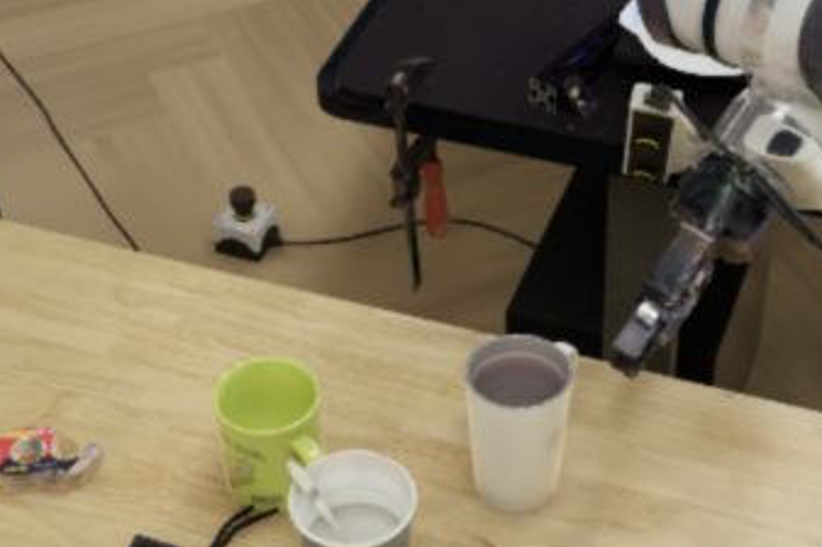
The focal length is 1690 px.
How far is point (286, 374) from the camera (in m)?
1.38
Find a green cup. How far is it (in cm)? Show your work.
Location: (252, 423)
Edge pixels: (219, 443), (321, 426)
Apparent span = sqrt((321 - 219)^2 + (443 - 426)^2) = 103 px
Actual span: about 8.2 cm
Depth = focal length * actual span / apparent span = 1690 * 8.2 / 103 = 134.5 cm
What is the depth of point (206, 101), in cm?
295.4
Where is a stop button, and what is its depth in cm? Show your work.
Location: (250, 242)
Edge pixels: (220, 216), (280, 231)
Apparent span = sqrt((280 - 220)^2 + (231 - 216)^2) = 62 px
Actual span: about 10.2 cm
Depth = focal length * actual span / apparent span = 1690 * 10.2 / 62 = 278.0 cm
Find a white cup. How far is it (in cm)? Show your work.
Location: (508, 472)
Edge pixels: (497, 506), (526, 334)
Apparent span = sqrt((526 - 497)^2 + (506 - 334)^2) = 174 px
Actual span: about 14.4 cm
Depth = focal length * actual span / apparent span = 1690 * 14.4 / 174 = 139.9 cm
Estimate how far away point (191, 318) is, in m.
1.55
